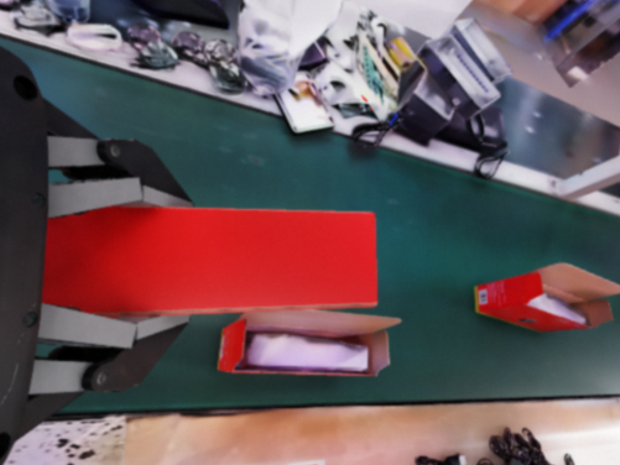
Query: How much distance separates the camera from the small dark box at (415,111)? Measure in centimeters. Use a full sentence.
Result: The small dark box at (415,111) appears at a camera distance of 58.0 centimetres.
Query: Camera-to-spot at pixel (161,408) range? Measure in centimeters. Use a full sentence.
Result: The scene depth at the spot at pixel (161,408) is 31.9 centimetres.
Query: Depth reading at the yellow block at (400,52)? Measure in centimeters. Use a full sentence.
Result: Seen from the camera, the yellow block at (400,52) lies at a depth of 64.5 centimetres.
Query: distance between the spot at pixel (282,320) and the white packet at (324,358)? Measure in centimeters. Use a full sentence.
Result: Measured in 3D, the distance from the spot at pixel (282,320) to the white packet at (324,358) is 7.1 centimetres.
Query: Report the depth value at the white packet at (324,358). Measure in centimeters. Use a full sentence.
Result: In camera coordinates, the white packet at (324,358) has a depth of 32.7 centimetres.
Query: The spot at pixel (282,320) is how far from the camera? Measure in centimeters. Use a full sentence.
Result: The camera is separated from the spot at pixel (282,320) by 29.3 centimetres.
